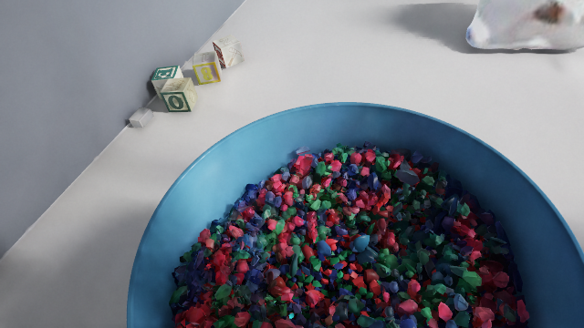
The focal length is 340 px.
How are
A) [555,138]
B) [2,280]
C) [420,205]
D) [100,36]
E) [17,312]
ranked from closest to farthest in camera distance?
[420,205]
[17,312]
[2,280]
[555,138]
[100,36]

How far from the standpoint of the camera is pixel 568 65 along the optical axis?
0.396 m

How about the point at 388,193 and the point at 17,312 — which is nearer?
the point at 388,193

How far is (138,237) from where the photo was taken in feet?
0.974

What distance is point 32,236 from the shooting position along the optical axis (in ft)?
1.018

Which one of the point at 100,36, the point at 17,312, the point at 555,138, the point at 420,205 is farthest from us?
the point at 100,36

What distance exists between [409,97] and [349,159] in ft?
0.717

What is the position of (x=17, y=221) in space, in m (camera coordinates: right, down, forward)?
(-0.247, 0.052, 0.305)

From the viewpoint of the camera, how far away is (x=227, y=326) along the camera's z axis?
136 mm

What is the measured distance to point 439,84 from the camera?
398mm

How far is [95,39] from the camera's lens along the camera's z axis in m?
0.350

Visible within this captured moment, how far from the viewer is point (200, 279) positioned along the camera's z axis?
155 mm

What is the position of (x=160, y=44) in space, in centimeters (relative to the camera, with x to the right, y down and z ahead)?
(-17.2, -15.6, 44.0)

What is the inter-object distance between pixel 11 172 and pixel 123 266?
13.1 cm

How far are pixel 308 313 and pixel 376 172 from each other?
83 mm

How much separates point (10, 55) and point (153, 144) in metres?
0.144

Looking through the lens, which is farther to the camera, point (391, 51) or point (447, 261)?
point (391, 51)

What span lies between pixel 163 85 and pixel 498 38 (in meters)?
0.415

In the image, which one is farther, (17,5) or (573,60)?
(573,60)

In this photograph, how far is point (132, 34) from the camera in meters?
0.395

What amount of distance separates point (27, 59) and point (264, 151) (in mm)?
246

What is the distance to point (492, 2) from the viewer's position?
1.360 ft

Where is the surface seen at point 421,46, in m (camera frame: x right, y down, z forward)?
(0.176, -0.161, 0.460)
